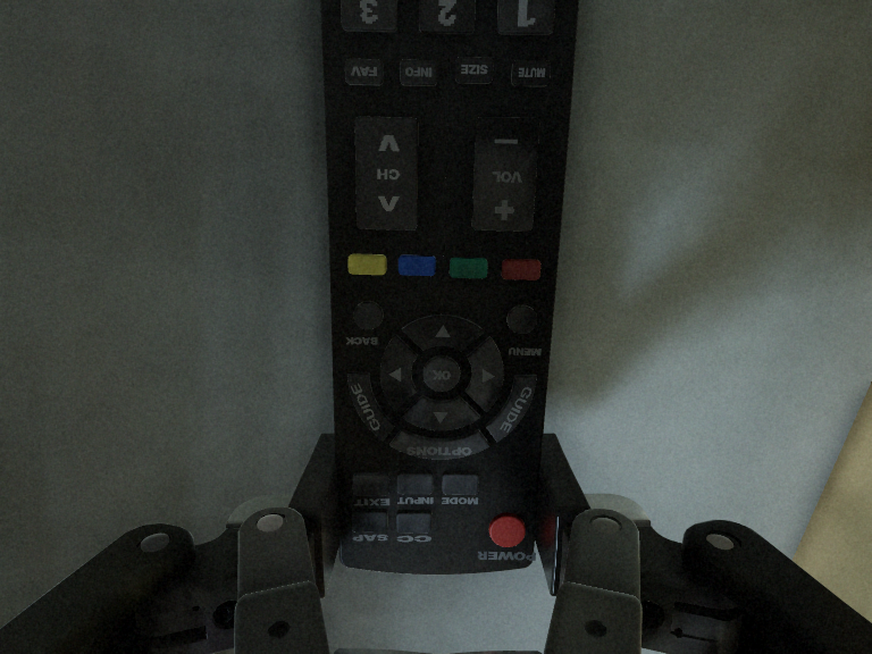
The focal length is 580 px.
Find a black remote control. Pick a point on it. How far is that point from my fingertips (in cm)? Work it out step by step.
Where the fingertips would meet: pixel (437, 458), depth ≈ 15.4 cm
Black remote control: pixel (437, 478), depth ≈ 13.2 cm
Ahead = object depth - fingertip depth = 13.2 - 15.4 = -2.2 cm
Right of the fingertips ≈ 0.0 cm
Down from the fingertips ≈ 0.0 cm
Distance = sqrt(ahead^2 + right^2 + down^2) = sqrt((-2.2)^2 + 0.0^2 + 0.0^2) = 2.2 cm
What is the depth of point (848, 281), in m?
0.158
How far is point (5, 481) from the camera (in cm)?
17.2
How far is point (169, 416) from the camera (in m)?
0.167
